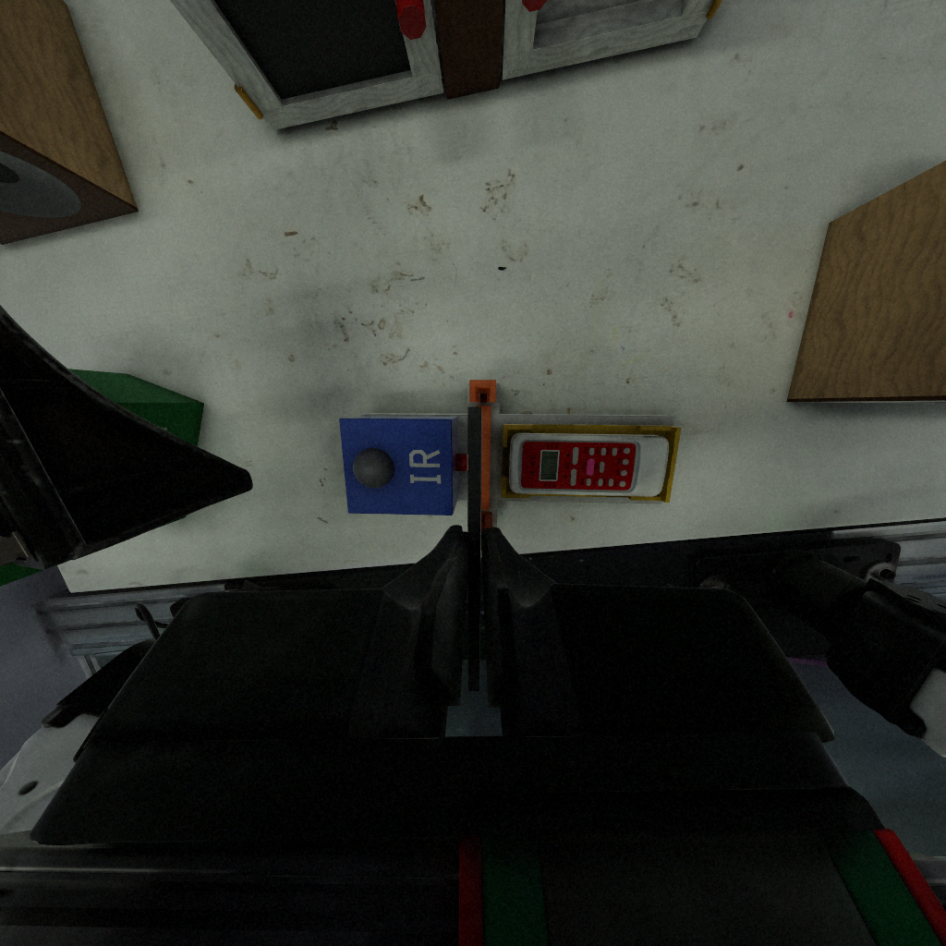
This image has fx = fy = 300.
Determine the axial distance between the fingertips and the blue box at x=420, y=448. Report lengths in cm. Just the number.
9.9
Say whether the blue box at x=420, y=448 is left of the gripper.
Yes
